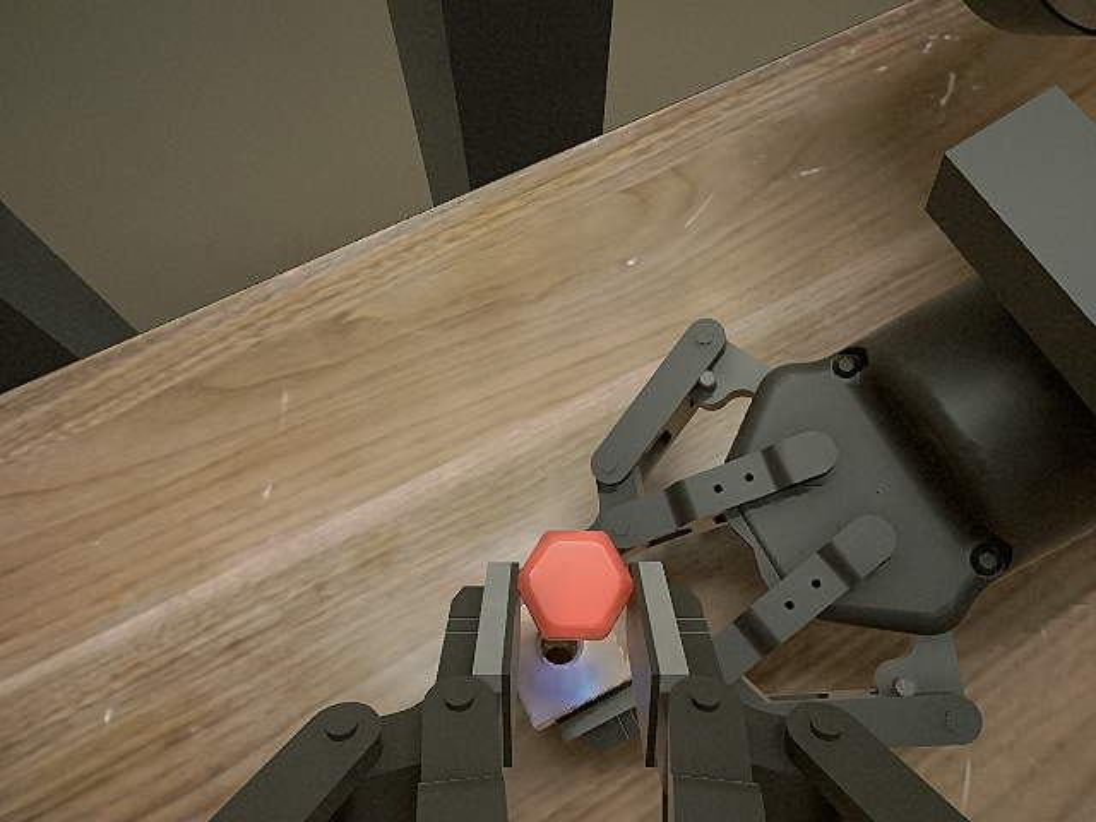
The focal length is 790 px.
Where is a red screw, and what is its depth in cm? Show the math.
Location: (579, 569)
Opposite edges: (575, 530), (575, 640)
Apparent size = 640 - 530 = 110 px
True size ≈ 2.2 cm
Distance = focal length * true size / apparent size = 790 * 2.2 / 110 = 15.8 cm
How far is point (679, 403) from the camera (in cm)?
23.4
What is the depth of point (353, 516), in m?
0.289
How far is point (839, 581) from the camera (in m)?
0.206
